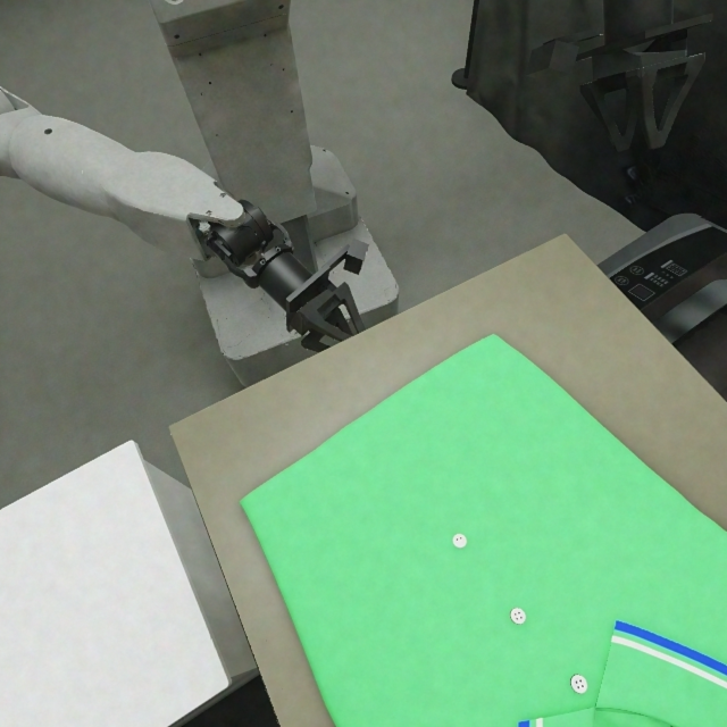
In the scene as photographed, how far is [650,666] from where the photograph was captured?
335 millimetres

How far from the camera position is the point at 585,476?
0.402 m

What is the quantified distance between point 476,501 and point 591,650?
12.2cm

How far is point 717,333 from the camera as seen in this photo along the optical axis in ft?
2.482

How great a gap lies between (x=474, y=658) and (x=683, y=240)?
0.805 m

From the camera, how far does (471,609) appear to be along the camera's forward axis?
35.9 centimetres

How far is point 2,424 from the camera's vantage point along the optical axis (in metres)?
1.486

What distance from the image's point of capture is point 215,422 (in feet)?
1.494

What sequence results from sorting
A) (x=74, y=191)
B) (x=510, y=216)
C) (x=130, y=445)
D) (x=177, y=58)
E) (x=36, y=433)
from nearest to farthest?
(x=74, y=191)
(x=177, y=58)
(x=130, y=445)
(x=36, y=433)
(x=510, y=216)

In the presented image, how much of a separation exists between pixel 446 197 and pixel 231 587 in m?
1.658

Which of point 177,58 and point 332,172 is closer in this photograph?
point 177,58

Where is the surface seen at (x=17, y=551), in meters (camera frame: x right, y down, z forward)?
(-0.548, 0.298, 0.794)

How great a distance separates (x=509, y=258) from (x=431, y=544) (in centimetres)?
143.6

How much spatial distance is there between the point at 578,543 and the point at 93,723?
71.0cm

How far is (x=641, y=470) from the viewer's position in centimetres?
40.4

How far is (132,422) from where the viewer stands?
1469 millimetres

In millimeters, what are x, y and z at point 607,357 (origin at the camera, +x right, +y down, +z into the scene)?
(226, -6, 465)

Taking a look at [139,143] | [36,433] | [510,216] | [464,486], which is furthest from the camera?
[139,143]

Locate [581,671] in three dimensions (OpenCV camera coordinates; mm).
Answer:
(145, 205, 333)

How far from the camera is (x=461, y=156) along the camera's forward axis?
189.0 cm

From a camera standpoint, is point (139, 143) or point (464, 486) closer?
point (464, 486)

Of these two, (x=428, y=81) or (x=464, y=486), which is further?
(x=428, y=81)

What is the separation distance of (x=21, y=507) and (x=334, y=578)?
705mm
